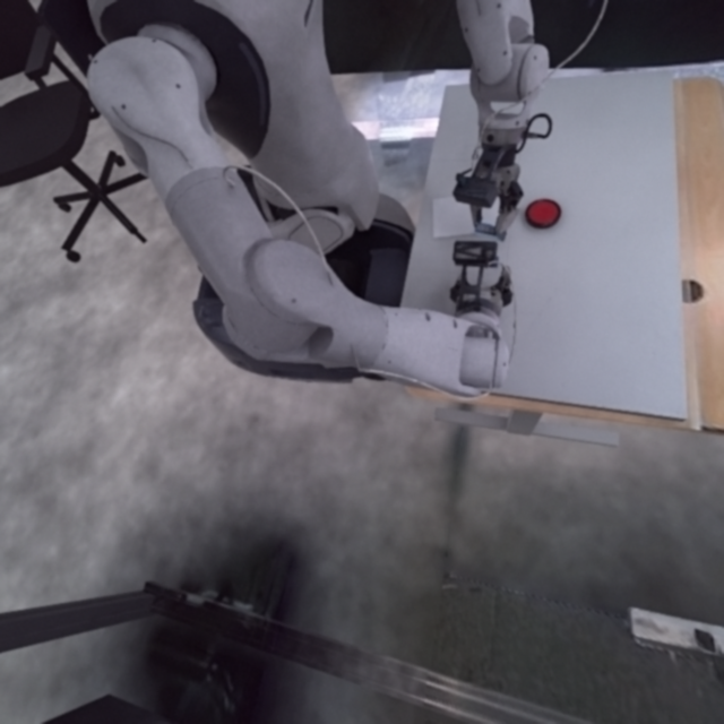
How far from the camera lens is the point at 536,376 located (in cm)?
76.3

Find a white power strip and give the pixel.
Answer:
(679, 628)

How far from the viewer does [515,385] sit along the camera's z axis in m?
0.766

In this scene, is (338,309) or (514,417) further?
(514,417)

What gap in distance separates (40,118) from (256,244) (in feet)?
6.237

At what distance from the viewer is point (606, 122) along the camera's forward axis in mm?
931

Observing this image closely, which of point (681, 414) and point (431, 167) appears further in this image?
point (431, 167)

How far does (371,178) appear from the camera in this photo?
37.00 inches

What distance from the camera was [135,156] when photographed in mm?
528

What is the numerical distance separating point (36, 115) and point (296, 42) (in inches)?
68.73

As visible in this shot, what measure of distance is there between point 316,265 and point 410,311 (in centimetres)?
14.5

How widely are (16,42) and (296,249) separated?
2007mm

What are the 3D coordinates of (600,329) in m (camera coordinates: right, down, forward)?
(0.428, -0.058, 0.768)

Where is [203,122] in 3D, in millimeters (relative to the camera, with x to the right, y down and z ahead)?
(-196, -295, 527)

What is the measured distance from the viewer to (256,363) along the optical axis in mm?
1320

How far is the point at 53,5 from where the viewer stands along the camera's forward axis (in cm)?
55.5

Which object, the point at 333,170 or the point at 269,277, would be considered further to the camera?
the point at 333,170

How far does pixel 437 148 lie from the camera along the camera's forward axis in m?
1.015
